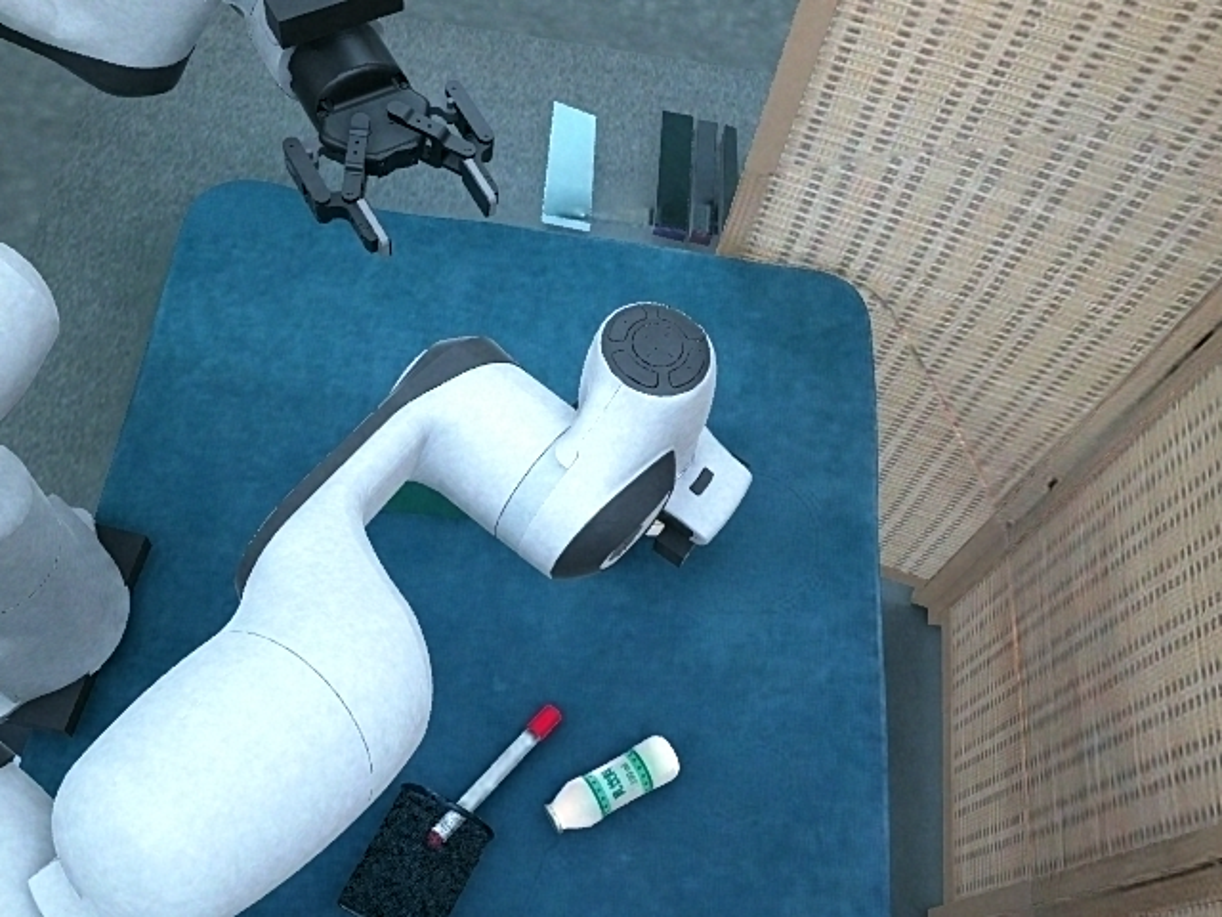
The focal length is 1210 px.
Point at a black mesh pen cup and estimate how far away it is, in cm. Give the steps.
Pixel: (480, 835)
Edges: (372, 841), (461, 890)
Size in pixels = sqrt((461 - 372)^2 + (890 - 841)^2) = 102 px
Real size: about 7.6 cm
Distance = focal length * real size / size in pixels = 1210 * 7.6 / 102 = 90.2 cm
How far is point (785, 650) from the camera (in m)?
1.066
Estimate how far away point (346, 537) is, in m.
0.624
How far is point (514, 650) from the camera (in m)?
1.035
